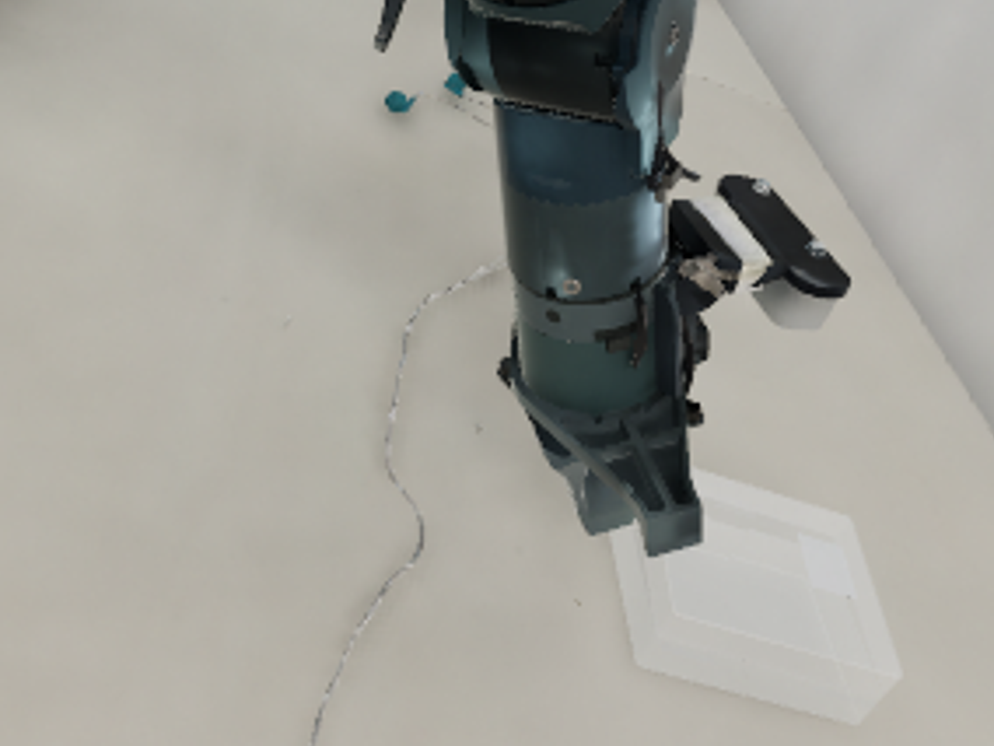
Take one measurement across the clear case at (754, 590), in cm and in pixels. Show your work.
True size ≈ 12.0 cm
Opposite edges: (612, 552), (888, 627)
Size in pixels = √((888 − 612)² + (627 − 552)²) = 286 px
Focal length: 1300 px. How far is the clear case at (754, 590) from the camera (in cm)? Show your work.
Depth = focal length × true size ÷ size in pixels = 1300 × 12.0 ÷ 286 = 54.5 cm
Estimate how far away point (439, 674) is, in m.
0.481
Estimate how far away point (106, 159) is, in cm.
69.1
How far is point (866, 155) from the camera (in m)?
1.124
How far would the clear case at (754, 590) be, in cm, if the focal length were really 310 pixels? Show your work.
Depth = focal length × true size ÷ size in pixels = 310 × 12.0 ÷ 286 = 13.0 cm
